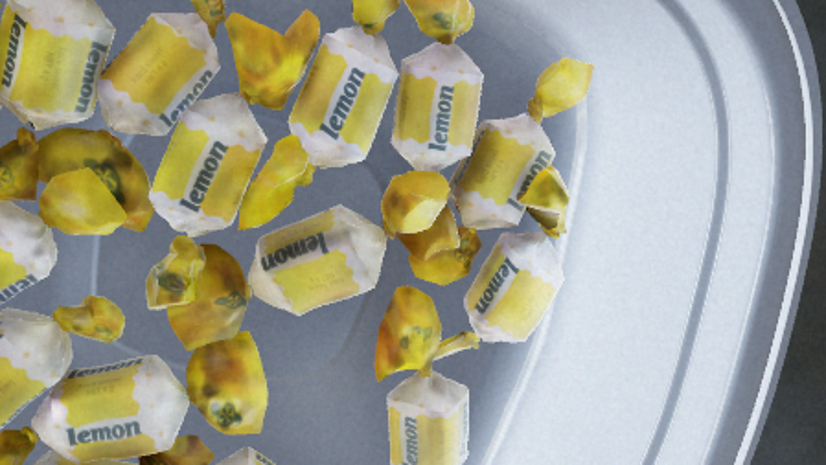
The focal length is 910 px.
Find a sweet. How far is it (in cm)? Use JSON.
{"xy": [420, 414], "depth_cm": 18.6}
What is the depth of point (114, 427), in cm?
17.0
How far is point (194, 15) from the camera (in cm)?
15.9
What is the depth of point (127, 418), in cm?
17.0
